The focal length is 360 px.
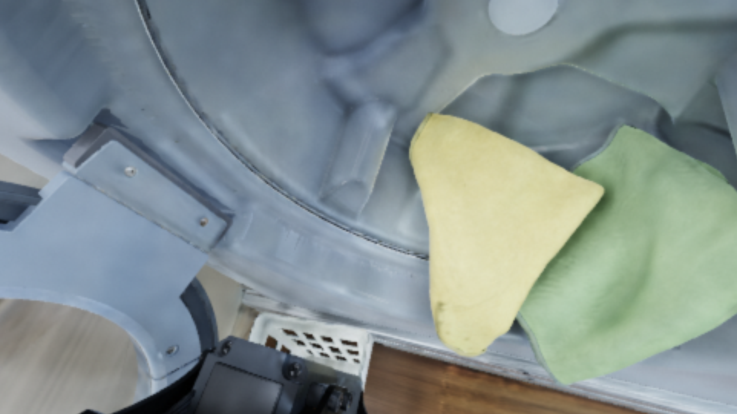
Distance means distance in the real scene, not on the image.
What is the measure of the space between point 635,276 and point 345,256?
0.149 meters

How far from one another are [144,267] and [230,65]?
0.095 metres

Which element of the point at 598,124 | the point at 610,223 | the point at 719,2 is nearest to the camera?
the point at 719,2

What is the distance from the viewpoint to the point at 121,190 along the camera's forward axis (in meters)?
0.138

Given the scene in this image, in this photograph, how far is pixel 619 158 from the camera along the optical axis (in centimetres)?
19.2

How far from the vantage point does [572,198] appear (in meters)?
0.174

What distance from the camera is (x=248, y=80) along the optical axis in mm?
169

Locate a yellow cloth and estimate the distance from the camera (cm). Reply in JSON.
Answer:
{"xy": [480, 218], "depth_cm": 19.1}

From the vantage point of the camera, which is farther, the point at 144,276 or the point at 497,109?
the point at 497,109

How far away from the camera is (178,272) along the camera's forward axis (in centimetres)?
17.0

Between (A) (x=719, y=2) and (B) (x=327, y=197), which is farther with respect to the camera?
(B) (x=327, y=197)

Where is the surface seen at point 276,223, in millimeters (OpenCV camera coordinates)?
(-53, 10, 205)

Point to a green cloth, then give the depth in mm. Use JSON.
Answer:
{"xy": [644, 281], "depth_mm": 157}

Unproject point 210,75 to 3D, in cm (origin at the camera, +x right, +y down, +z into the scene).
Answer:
(-6.3, -5.2, 14.6)

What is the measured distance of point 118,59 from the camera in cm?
11.6

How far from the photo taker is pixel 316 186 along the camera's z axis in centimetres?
20.6

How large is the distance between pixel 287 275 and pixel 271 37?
127 millimetres

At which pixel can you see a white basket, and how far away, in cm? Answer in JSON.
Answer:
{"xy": [259, 330], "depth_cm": 28.8}

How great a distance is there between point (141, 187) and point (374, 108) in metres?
0.127

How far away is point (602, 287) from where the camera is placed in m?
0.169
